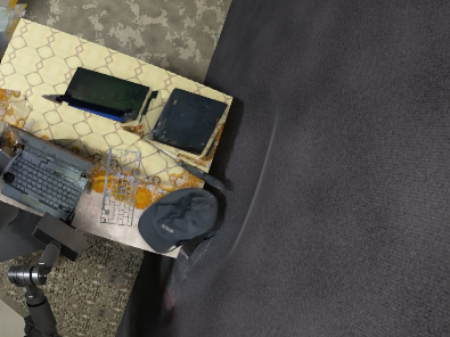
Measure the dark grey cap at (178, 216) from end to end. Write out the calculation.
Real size ≈ 29.4 cm
Edge pixels: (142, 237), (216, 196)
Apparent size = √((216 - 142)² + (237 - 196)²) = 85 px
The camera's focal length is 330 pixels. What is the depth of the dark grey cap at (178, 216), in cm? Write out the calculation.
Depth = focal length · real size / apparent size = 330 · 29.4 / 85 = 114.1 cm
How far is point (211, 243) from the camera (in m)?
1.159
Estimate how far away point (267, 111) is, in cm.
114.2
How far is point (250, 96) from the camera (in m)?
1.220
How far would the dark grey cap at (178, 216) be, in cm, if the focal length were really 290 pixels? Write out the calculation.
Depth = focal length · real size / apparent size = 290 · 29.4 / 85 = 100.3 cm
